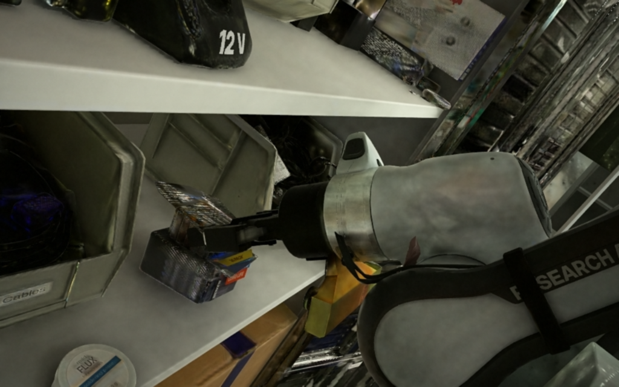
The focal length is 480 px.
Does the grey bin at (x=100, y=148) sit beyond the 20 cm mark from the camera? Yes.
How far does the grey bin at (x=100, y=148) sit from the surface at (x=212, y=170)? 27 cm.
I want to know how far the surface at (x=29, y=158) is from the surface at (x=57, y=211). 9 cm.
How far into the scene is the surface at (x=184, y=127), counting from the camera? 72 cm.
Am I right that the surface at (x=29, y=158) is closer to the camera than the surface at (x=212, y=170), or not? Yes.
At what distance from the camera does the surface at (x=340, y=186) appear? 44 cm.
Estimate the camera's range to the surface at (x=353, y=358). 104 cm.
Which is nearer to us in this shot, the surface at (x=567, y=307) or the surface at (x=57, y=211)? The surface at (x=567, y=307).
